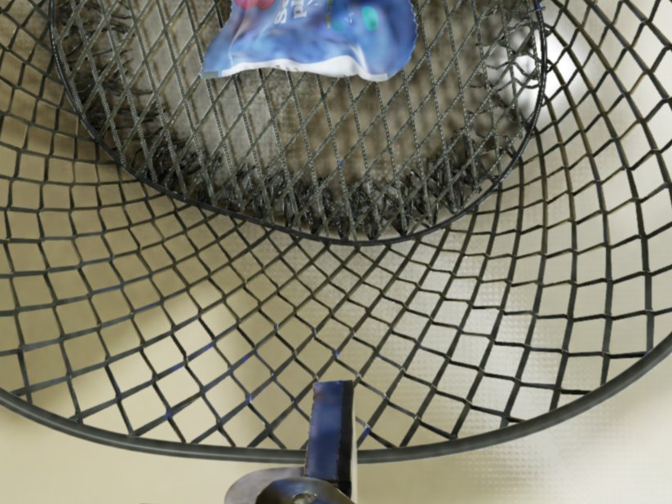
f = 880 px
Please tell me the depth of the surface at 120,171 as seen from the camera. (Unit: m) Roughly 0.277 m.
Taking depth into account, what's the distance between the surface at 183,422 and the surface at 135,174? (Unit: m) Roughly 0.090 m.
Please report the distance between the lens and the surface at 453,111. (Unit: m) Roughly 0.279 m.
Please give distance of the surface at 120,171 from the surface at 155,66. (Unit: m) Roughly 0.034 m.
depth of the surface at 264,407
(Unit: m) Roughly 0.309 m.
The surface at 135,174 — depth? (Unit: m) Roughly 0.281 m.
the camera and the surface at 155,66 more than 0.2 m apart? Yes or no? Yes.
